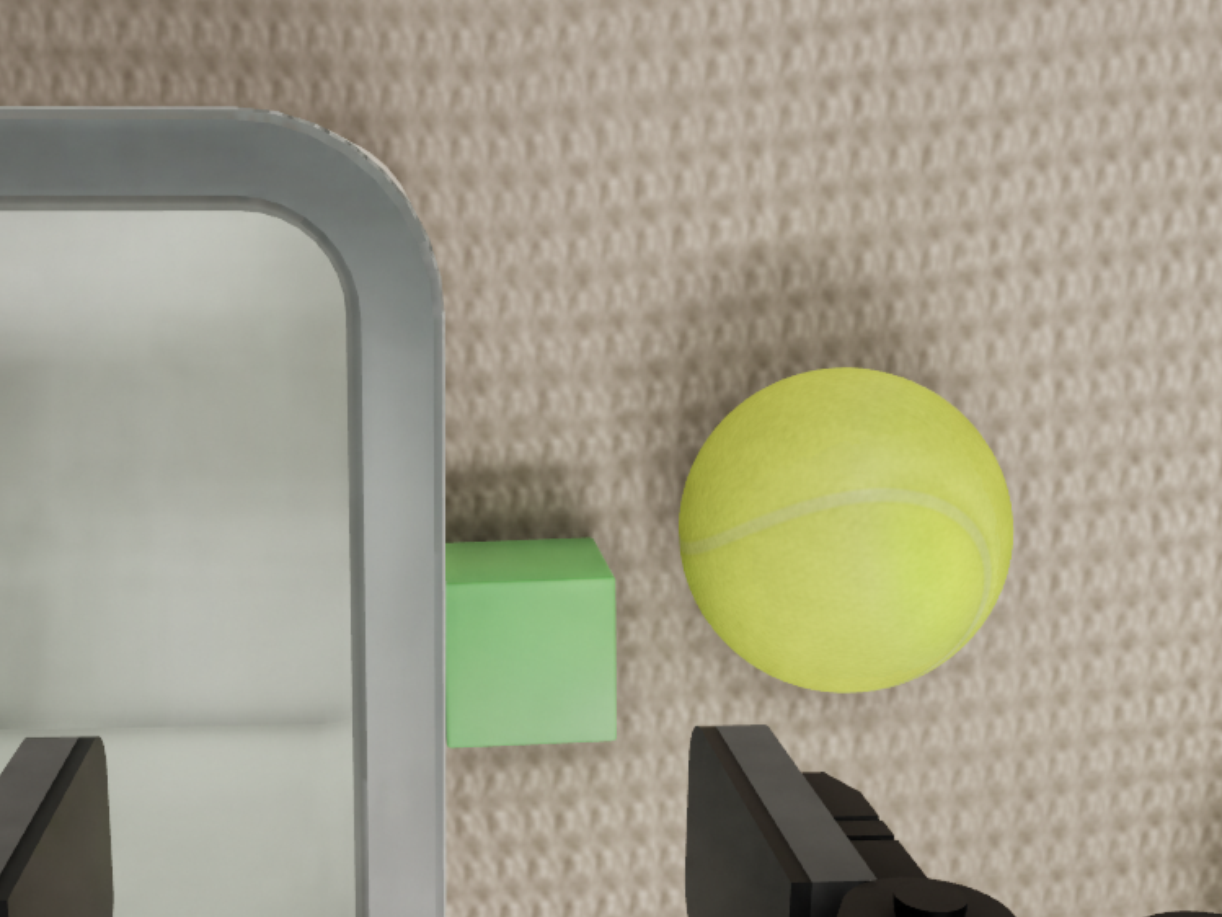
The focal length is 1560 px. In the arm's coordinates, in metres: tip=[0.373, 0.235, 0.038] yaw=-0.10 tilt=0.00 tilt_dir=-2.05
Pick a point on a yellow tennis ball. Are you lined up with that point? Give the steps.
Yellow tennis ball: at (783, 540)
Where the gripper would land: (398, 685)
Gap right in the image ≈ 0.074 m
Gap up in the image ≈ -0.007 m (as if seen from straight overhead; perspective puts the point's pixel above the landing spot)
Image right, in the arm's axes = (cos(yaw), sin(yaw)) = (cos(-0.10), sin(-0.10)) = (0.995, -0.100)
Image up, in the arm's axes = (-sin(yaw), cos(yaw)) = (0.100, 0.995)
Move = gap right × image right + gap up × image up = 0.074 × (0.995, -0.100) + (-0.007) × (0.100, 0.995) = (0.073, -0.014) m
Target = tip + move = (0.373, 0.235) + (0.073, -0.014) = (0.446, 0.221) m
Length of the move = √(0.073² + (-0.014)²) = 0.074 m
Lined up (within 0.02 m)? 0.074 ≥ 0.02, so no
